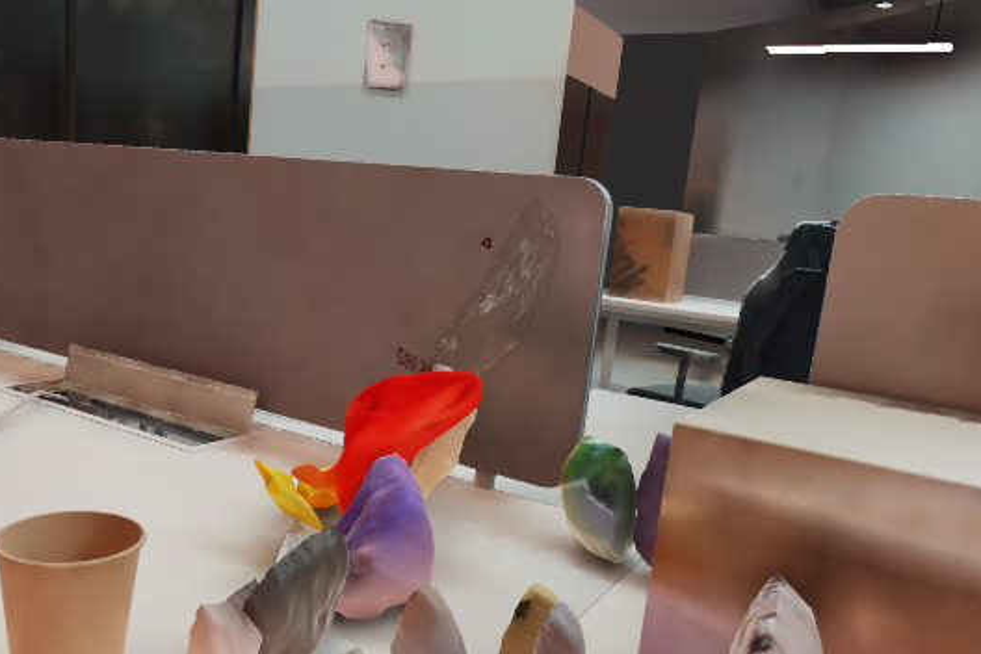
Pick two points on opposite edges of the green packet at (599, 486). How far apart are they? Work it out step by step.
True span ≈ 10.6 cm
Opposite edges: (599, 438), (599, 555)
Span in the image = 555 - 438 = 117 px
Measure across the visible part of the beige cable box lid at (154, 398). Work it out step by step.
True span ≈ 6.7 cm
Opposite edges: (150, 416), (163, 368)
Span in the image = sqrt((163 - 150)^2 + (416 - 368)^2) = 50 px
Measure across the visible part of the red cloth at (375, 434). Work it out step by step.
True span ≈ 17.2 cm
Opposite edges: (311, 486), (454, 371)
Span in the image = sqrt((454 - 311)^2 + (486 - 371)^2) = 184 px
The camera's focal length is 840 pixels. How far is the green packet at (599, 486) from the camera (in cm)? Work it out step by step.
Distance = focal length * true span / span in the image = 840 * 10.6 / 117 = 76.1 cm
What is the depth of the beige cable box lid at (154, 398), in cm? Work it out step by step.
Distance = focal length * true span / span in the image = 840 * 6.7 / 50 = 112.6 cm
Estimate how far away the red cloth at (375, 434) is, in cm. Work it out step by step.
Distance = focal length * true span / span in the image = 840 * 17.2 / 184 = 78.5 cm
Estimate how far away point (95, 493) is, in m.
0.795
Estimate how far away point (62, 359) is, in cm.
137.5
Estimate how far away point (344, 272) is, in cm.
98.7
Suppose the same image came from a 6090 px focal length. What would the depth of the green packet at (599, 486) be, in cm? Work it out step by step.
Distance = focal length * true span / span in the image = 6090 * 10.6 / 117 = 551.7 cm
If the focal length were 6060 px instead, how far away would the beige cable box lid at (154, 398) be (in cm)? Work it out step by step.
Distance = focal length * true span / span in the image = 6060 * 6.7 / 50 = 812.0 cm
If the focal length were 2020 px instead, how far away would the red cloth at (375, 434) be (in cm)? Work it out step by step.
Distance = focal length * true span / span in the image = 2020 * 17.2 / 184 = 188.8 cm
